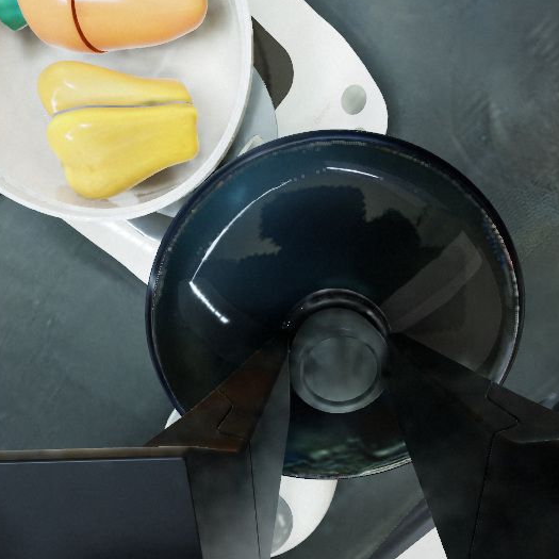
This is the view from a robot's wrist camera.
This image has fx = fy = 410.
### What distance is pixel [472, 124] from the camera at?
22.5 cm.

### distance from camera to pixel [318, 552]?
32.2 cm.

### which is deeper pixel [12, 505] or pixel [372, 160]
Pixel [372, 160].

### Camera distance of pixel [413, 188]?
10.5 cm.

